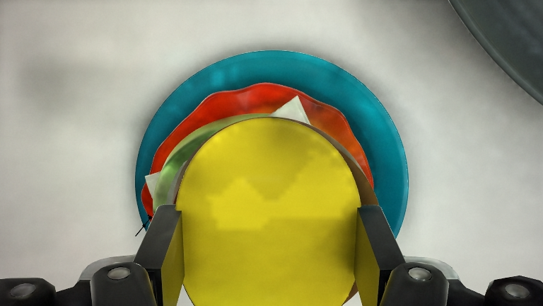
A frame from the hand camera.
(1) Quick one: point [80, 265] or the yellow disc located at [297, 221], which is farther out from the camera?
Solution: point [80, 265]
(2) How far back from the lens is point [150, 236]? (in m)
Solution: 0.148
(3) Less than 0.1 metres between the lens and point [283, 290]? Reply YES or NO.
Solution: NO
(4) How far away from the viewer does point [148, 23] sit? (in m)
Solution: 0.212
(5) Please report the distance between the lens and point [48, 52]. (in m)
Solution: 0.217
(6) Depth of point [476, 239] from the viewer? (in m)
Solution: 0.224
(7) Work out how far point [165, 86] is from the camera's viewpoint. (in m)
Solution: 0.218
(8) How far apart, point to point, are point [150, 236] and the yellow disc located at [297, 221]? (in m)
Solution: 0.042
